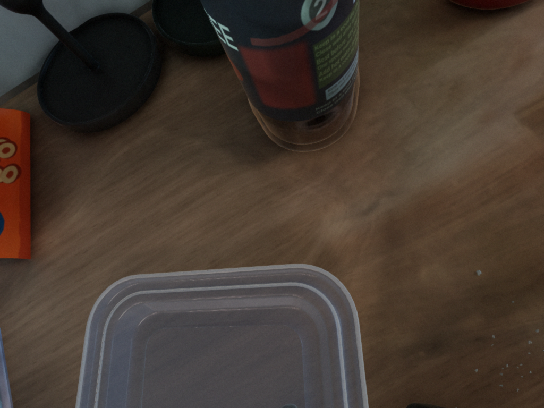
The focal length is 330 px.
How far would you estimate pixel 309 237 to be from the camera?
0.193 m

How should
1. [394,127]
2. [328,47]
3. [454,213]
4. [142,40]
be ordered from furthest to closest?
[142,40], [394,127], [454,213], [328,47]

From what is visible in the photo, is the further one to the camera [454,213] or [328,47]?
[454,213]

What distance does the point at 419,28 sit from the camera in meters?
0.219

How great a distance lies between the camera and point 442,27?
21.5 centimetres

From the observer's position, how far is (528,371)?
5.96 inches

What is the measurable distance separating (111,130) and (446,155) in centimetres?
23.3

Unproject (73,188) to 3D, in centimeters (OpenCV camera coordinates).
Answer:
(-14.6, -1.2, 24.4)

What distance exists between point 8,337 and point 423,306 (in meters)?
0.258

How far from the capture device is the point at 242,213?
20.7 centimetres

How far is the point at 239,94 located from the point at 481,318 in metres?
0.197

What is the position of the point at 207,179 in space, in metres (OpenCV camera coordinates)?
(-0.043, -0.016, 0.221)

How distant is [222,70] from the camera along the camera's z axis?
24.6 cm

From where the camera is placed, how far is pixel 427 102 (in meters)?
0.202

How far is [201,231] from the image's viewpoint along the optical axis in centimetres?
21.0

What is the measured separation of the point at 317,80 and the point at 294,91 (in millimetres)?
11

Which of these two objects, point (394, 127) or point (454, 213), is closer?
point (454, 213)
